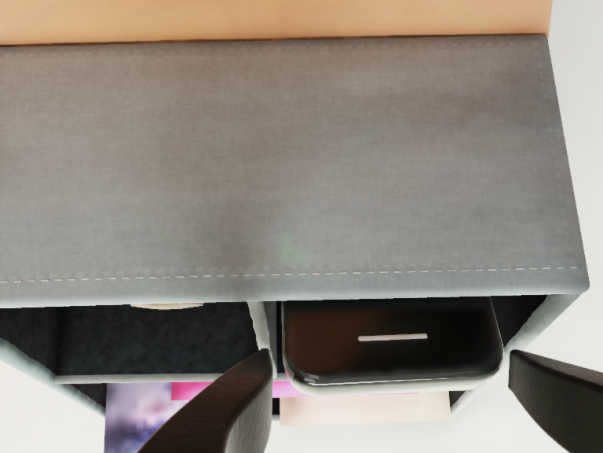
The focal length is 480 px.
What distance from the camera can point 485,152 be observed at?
5.23 inches

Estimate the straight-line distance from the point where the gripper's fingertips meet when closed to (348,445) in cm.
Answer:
15.1

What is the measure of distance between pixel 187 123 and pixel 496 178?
0.087 metres

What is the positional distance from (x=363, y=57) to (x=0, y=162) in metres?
0.107

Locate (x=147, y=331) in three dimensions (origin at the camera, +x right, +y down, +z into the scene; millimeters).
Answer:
(-61, 41, 188)

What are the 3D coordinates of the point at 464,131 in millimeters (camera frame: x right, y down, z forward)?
(46, -27, 134)

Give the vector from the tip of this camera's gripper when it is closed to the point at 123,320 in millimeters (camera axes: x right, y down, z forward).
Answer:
(-102, -7, 42)

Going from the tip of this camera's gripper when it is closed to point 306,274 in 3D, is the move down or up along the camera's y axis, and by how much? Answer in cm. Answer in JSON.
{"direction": "up", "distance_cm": 3.2}

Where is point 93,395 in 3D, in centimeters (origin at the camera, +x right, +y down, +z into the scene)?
(-9.5, 7.7, 21.8)

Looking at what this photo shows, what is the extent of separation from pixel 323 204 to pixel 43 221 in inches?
2.97

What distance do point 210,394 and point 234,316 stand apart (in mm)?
80

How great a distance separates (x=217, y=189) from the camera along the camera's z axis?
0.429ft

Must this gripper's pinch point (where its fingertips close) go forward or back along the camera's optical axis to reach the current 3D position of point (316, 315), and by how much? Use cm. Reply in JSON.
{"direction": "back", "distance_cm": 2.1}

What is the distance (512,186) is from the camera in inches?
5.14

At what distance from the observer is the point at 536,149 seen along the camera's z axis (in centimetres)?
13.3

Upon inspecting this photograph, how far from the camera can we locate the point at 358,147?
133mm

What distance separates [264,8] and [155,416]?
19.3cm

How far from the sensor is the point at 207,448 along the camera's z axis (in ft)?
0.284

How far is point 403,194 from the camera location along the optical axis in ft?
0.427

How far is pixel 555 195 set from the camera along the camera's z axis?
0.130 meters

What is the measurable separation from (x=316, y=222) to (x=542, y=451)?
195 millimetres

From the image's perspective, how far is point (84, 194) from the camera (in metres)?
0.131
